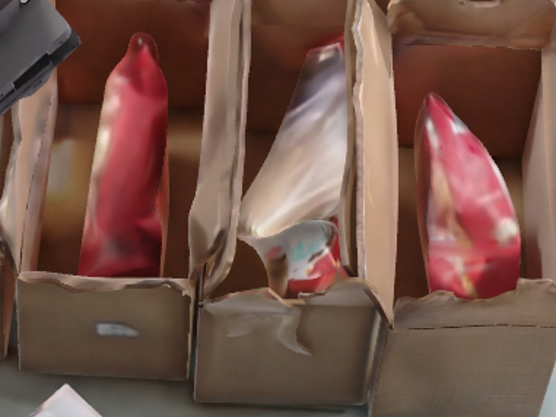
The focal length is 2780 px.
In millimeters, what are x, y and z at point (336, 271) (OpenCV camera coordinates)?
(36, 40, 1737)

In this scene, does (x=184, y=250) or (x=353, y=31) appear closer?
(x=353, y=31)

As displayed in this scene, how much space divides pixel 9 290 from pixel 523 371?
0.332m

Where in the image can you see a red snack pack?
(450, 200)

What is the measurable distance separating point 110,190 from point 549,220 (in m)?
0.277

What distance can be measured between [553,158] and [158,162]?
0.253 m

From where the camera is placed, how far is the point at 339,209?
1679 millimetres

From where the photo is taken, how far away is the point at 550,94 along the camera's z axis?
1.783 metres

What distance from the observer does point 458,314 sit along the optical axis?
1.675 m

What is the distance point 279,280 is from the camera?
1.761 metres

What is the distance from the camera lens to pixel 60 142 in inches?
74.96

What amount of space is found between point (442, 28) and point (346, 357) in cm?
22.1

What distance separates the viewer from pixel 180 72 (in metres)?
1.881

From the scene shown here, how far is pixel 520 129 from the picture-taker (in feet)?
6.194

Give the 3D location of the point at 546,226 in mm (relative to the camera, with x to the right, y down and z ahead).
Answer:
(170, 12, 1770)

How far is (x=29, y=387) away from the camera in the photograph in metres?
1.818
